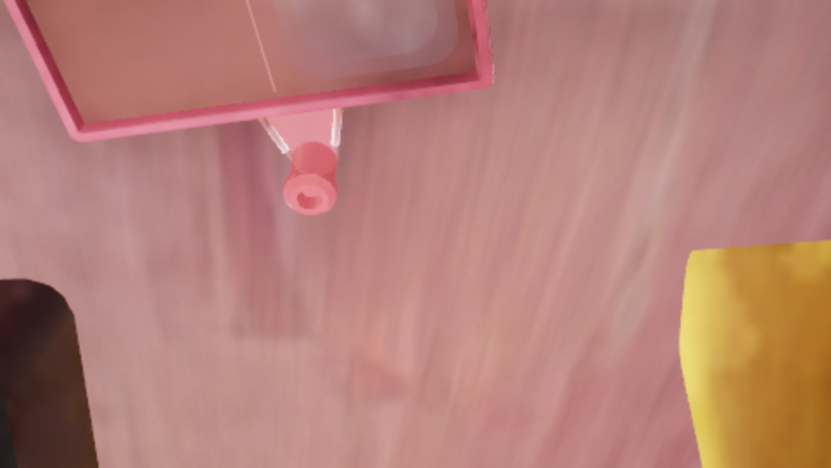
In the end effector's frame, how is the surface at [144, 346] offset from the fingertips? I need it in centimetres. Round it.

left: 6 centimetres, down: 7 centimetres, forward: 13 centimetres

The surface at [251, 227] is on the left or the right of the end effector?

left

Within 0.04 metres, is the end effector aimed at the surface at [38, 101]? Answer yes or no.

no

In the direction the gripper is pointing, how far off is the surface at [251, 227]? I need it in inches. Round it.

5 inches

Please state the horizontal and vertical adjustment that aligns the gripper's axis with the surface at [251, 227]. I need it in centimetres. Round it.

left: 3 centimetres, down: 3 centimetres

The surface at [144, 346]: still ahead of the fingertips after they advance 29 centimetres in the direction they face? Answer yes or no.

no

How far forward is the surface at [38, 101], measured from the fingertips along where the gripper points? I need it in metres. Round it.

0.10 metres

